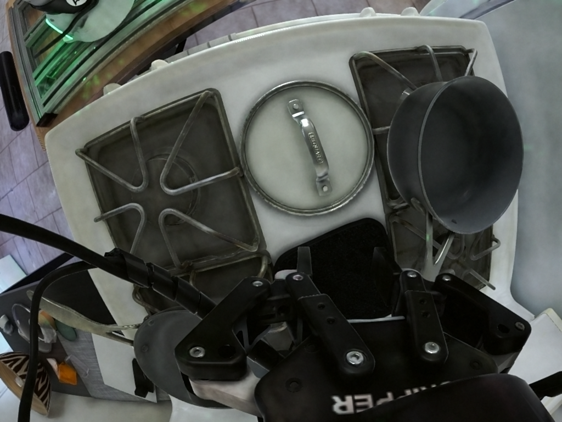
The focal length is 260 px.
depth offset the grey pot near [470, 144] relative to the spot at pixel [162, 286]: 17 cm
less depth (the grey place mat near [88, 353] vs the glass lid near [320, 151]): The glass lid
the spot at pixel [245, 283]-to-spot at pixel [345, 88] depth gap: 19 cm
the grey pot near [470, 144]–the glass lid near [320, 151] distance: 22 cm
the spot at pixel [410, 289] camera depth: 10 cm
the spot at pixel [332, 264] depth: 34 cm
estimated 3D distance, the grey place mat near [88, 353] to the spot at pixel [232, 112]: 84 cm
